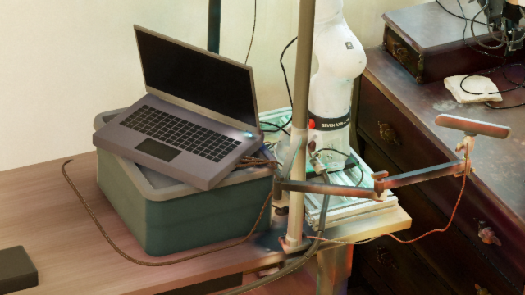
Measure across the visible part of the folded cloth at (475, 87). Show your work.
Physical span ≈ 14.6 cm
Edge pixels: (448, 89), (497, 87)
Span in pixels = √((497 - 448)² + (89 - 87)²) = 49 px
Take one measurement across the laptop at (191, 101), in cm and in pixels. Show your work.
Physical span ≈ 32.0 cm
Edge pixels: (164, 174), (210, 51)
Span in pixels = √((210 - 164)² + (174 - 51)²) = 131 px
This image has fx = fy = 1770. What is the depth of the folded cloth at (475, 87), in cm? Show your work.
Distance = focal length × physical span / span in pixels = 1770 × 14.6 / 49 = 527.4 cm
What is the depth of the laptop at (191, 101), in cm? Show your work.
Distance = focal length × physical span / span in pixels = 1770 × 32.0 / 131 = 432.4 cm
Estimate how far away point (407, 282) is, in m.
5.29
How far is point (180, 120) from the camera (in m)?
4.48
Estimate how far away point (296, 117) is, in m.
4.22
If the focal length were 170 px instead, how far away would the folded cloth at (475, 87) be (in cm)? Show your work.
Distance = focal length × physical span / span in pixels = 170 × 14.6 / 49 = 50.7 cm
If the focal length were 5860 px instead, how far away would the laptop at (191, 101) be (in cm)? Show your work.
Distance = focal length × physical span / span in pixels = 5860 × 32.0 / 131 = 1431.5 cm
